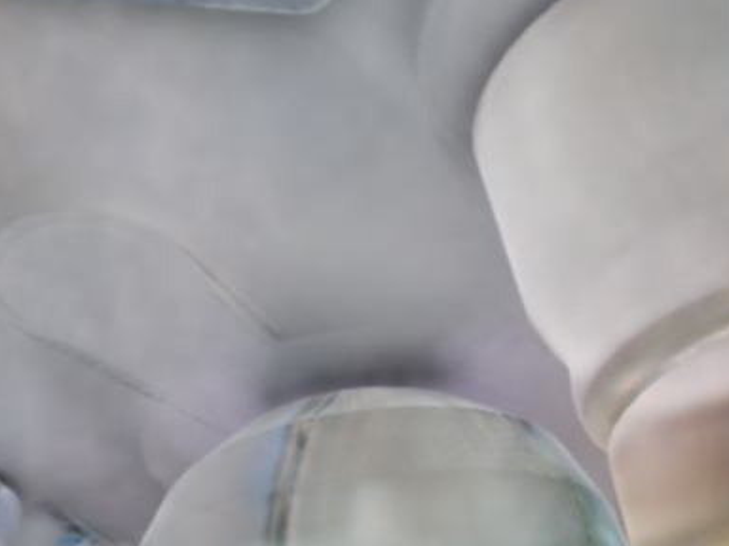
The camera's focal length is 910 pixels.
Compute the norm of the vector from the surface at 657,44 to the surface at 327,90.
3.0 in
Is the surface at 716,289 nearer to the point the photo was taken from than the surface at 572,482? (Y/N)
Y
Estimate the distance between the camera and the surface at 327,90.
8.5 in
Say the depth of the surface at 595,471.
15.2 in
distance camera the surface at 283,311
11.3 in
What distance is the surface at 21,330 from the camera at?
11.4 in
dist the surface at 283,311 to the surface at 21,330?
3.4 in
